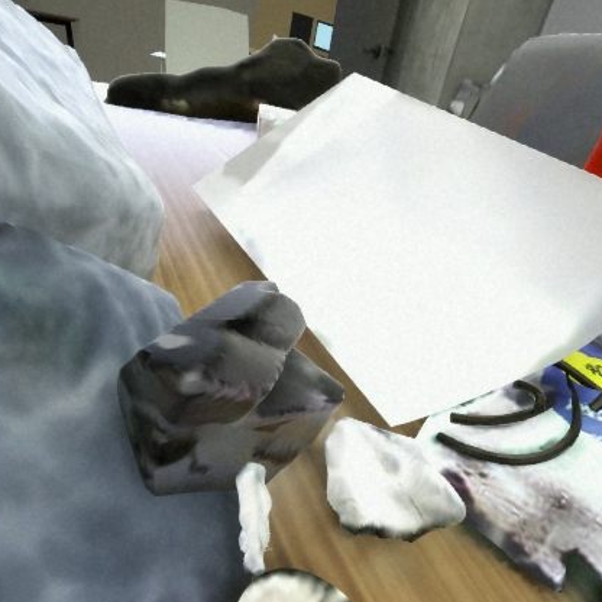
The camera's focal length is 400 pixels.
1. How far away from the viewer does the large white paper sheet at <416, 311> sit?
around 0.230 meters
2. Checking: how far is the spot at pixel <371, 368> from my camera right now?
around 0.205 meters
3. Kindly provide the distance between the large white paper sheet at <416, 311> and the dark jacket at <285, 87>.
around 0.828 meters
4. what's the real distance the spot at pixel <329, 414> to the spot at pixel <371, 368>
around 0.044 meters
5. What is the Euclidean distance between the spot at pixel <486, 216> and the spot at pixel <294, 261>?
around 0.127 meters
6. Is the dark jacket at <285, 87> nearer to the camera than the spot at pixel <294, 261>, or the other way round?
the spot at pixel <294, 261>
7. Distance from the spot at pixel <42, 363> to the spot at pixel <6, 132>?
around 0.083 meters
